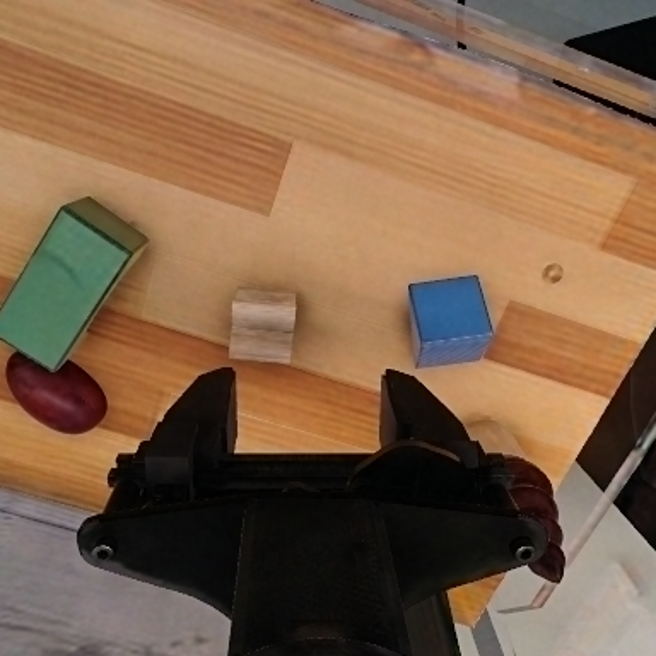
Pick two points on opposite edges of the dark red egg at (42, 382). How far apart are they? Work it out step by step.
True size: about 4.8 cm
Edge pixels: (9, 357), (98, 424)
Size in pixels = sqrt((98 - 9)^2 + (424 - 357)^2) = 111 px
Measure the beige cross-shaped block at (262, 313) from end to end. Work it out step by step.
True size: about 3.0 cm
Edge pixels: (259, 360), (265, 288)
Size in pixels = sqrt((265 - 259)^2 + (360 - 288)^2) = 72 px
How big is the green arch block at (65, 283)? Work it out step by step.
True size: about 6.5 cm
Edge pixels: (20, 352), (112, 212)
Size in pixels = sqrt((112 - 20)^2 + (352 - 212)^2) = 168 px
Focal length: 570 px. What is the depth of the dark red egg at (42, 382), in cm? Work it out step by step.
Depth = focal length * true size / size in pixels = 570 * 4.8 / 111 = 24.6 cm
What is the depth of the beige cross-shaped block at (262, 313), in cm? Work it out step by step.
Depth = focal length * true size / size in pixels = 570 * 3.0 / 72 = 23.8 cm
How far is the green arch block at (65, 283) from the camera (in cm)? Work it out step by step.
Depth = focal length * true size / size in pixels = 570 * 6.5 / 168 = 22.1 cm
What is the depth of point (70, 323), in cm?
21.6
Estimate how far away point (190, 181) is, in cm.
22.5
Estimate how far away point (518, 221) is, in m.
0.229
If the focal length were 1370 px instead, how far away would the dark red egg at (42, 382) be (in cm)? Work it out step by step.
Depth = focal length * true size / size in pixels = 1370 * 4.8 / 111 = 59.2 cm
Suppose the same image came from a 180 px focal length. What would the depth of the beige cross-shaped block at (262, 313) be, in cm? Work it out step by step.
Depth = focal length * true size / size in pixels = 180 * 3.0 / 72 = 7.5 cm
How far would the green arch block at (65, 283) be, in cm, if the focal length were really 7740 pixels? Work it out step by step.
Depth = focal length * true size / size in pixels = 7740 * 6.5 / 168 = 299.5 cm
